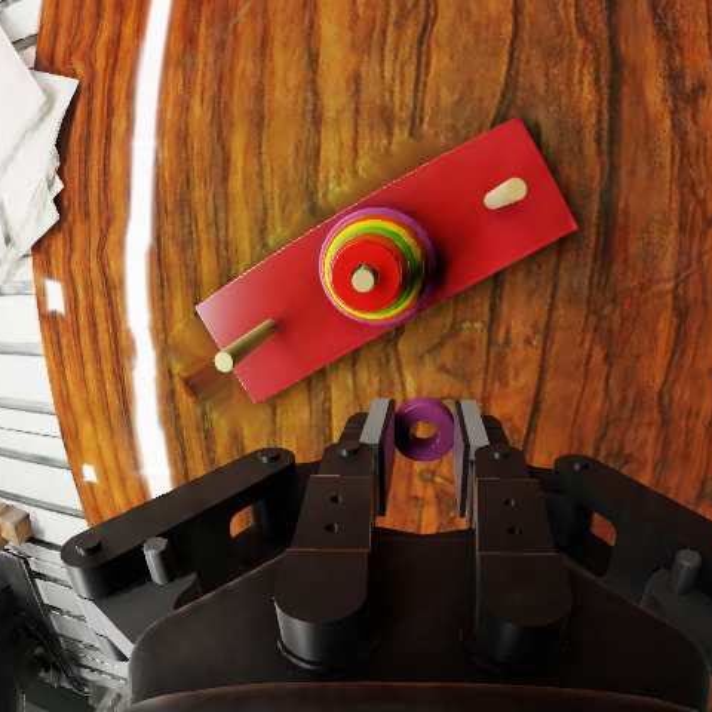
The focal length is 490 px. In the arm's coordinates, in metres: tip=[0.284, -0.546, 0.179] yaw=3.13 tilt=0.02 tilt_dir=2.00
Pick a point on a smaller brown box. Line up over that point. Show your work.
Smaller brown box: at (9, 518)
Where the gripper would land: (424, 356)
Offset right in the image ≈ -0.309 m
Offset up in the image ≈ -0.131 m
Image right, in the arm's axes = (cos(yaw), sin(yaw)) = (cos(3.13), sin(3.13)) = (-1.000, 0.012)
Image up, in the arm's axes = (-sin(yaw), cos(yaw)) = (-0.012, -1.000)
Move = offset right × image right + offset up × image up = -0.309 × (-1.000, 0.012) + (-0.131) × (-0.012, -1.000) = (0.311, 0.127) m
New position = tip + move = (0.284, -0.546) + (0.311, 0.127) = (0.595, -0.419) m
Length of the move = √(0.311² + 0.127²) = 0.336 m
Lined up to begin with (within 0.02 m)? 0.336 ≥ 0.02, so no
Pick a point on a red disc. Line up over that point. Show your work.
Red disc: at (387, 269)
Where the gripper would land: (424, 356)
Offset right in the image ≈ -0.014 m
Offset up in the image ≈ 0.049 m
Image right, in the arm's axes = (cos(yaw), sin(yaw)) = (cos(3.13), sin(3.13)) = (-1.000, 0.012)
Image up, in the arm's axes = (-sin(yaw), cos(yaw)) = (-0.012, -1.000)
Move = offset right × image right + offset up × image up = -0.014 × (-1.000, 0.012) + 0.049 × (-0.012, -1.000) = (0.013, -0.049) m
New position = tip + move = (0.284, -0.546) + (0.013, -0.049) = (0.297, -0.595) m
Length of the move = √(0.013² + (-0.049)²) = 0.051 m
Lined up to begin with (within 0.02 m)? 0.051 ≥ 0.02, so no
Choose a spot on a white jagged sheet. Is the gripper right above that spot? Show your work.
White jagged sheet: at (46, 211)
Where the gripper would land: (424, 356)
Offset right in the image ≈ -0.217 m
Offset up in the image ≈ 0.082 m
Image right, in the arm's axes = (cos(yaw), sin(yaw)) = (cos(3.13), sin(3.13)) = (-1.000, 0.012)
Image up, in the arm's axes = (-sin(yaw), cos(yaw)) = (-0.012, -1.000)
Move = offset right × image right + offset up × image up = -0.217 × (-1.000, 0.012) + 0.082 × (-0.012, -1.000) = (0.216, -0.085) m
New position = tip + move = (0.284, -0.546) + (0.216, -0.085) = (0.500, -0.631) m
Length of the move = √(0.216² + (-0.085)²) = 0.232 m
Lined up (within 0.02 m)? 0.232 ≥ 0.02, so no
